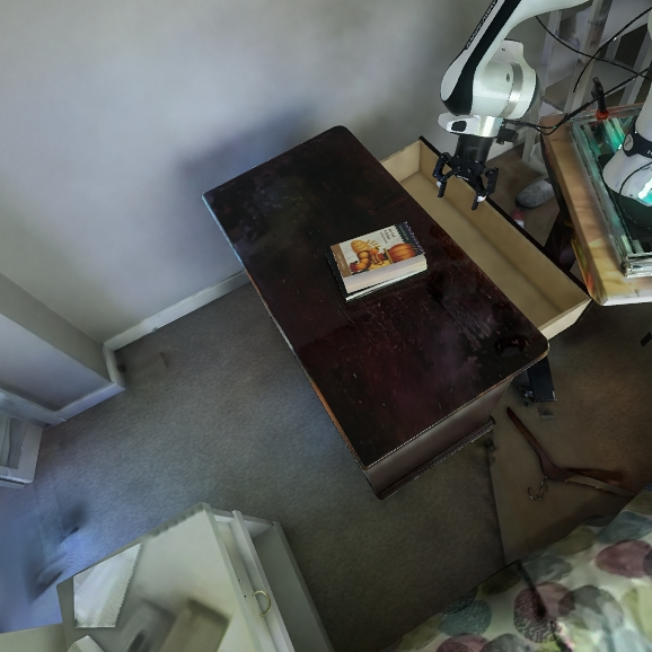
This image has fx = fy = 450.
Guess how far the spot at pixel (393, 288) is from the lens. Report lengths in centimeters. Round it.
110 cm.
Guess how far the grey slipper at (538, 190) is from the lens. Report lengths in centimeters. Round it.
206 cm.
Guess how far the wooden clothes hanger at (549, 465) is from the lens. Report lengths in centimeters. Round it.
157 cm.
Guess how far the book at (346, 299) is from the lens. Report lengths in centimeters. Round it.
109 cm.
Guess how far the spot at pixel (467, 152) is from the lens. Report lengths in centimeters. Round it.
99 cm.
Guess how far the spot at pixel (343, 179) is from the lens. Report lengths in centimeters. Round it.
128 cm.
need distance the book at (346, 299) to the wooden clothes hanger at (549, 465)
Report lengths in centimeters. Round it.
103 cm.
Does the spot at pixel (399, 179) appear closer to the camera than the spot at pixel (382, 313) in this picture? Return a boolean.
False
